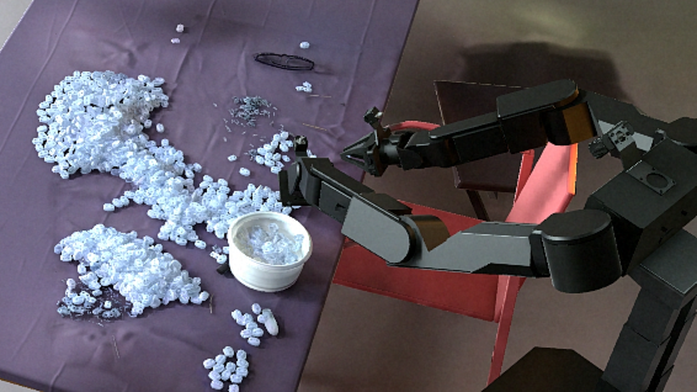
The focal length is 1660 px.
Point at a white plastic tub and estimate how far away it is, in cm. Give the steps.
Pixel: (253, 274)
Endpoints: (229, 251), (311, 251)
Span in pixels = 311 - 229 = 82 px
Physical span ≈ 16.2 cm
Distance from the camera = focal length * physical span / span in pixels = 1660 * 16.2 / 82 = 328.0 cm
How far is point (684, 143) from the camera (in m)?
3.035
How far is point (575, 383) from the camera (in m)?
3.582
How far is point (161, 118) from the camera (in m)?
3.610
